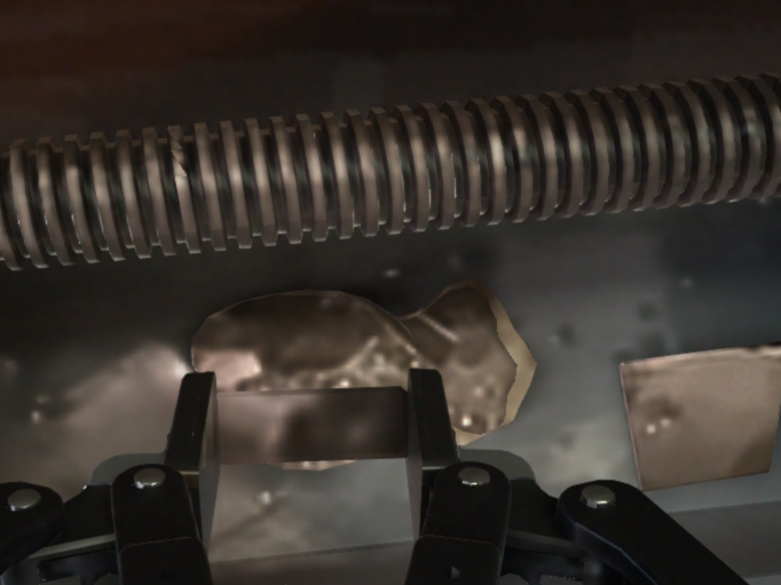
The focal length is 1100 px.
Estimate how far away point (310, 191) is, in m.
0.249
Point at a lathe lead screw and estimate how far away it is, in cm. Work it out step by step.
Position in the image: (678, 143)
Endpoints: (313, 125), (324, 240)
Span in pixels = sqrt((324 - 313)^2 + (240 - 125)^2) = 116 px
Physical span: about 2.7 cm
Distance from the camera = focal length * physical span / span in pixels = 1100 * 2.7 / 116 = 25.6 cm
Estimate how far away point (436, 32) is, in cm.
27.6
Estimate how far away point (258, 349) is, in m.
0.416
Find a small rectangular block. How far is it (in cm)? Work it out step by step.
Position in the image: (320, 426)
Endpoints: (216, 428), (407, 421)
Span in pixels = sqrt((407 - 216)^2 + (428 - 421)^2) = 191 px
Physical span: about 3.7 cm
Distance from the camera = focal length * physical span / span in pixels = 1100 * 3.7 / 191 = 21.3 cm
